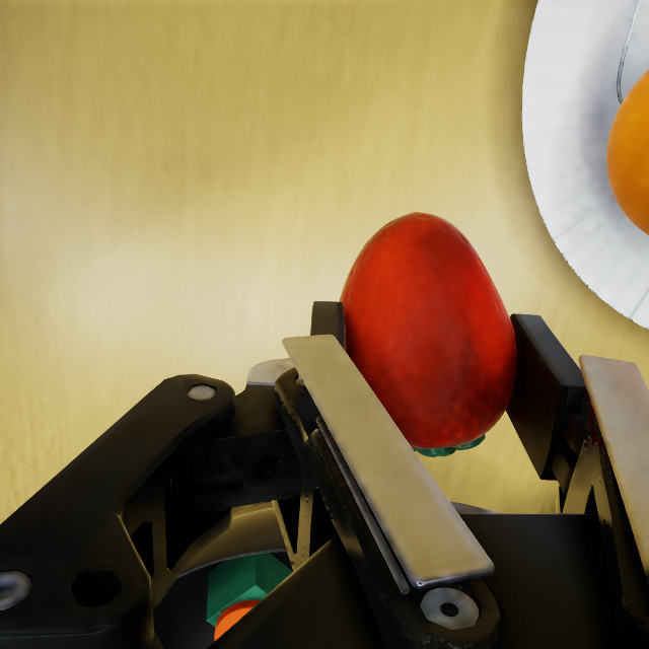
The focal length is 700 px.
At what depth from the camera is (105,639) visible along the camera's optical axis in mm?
74

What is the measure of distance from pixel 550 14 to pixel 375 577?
0.723 feet

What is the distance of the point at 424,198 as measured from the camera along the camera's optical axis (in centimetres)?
27.8

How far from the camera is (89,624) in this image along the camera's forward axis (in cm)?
7.3

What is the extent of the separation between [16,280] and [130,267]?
4.7cm

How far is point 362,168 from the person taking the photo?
0.897 feet

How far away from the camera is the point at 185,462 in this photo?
0.395 feet

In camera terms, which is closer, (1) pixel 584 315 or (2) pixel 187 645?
(1) pixel 584 315

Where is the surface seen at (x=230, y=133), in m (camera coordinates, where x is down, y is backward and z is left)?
(-0.073, -0.267, 0.036)

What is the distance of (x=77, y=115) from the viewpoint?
0.863ft

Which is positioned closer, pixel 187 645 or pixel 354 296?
pixel 354 296

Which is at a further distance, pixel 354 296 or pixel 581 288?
pixel 581 288

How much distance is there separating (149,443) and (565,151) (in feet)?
0.685

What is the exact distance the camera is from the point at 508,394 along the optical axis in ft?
0.520

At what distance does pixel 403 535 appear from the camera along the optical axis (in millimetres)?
77

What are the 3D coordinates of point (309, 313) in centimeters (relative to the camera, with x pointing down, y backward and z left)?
(-0.4, -29.7, 0.6)

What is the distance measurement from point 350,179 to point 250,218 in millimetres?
42

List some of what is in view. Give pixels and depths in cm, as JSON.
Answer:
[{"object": "thin grey strand", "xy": [620, 97], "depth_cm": 26.0}]
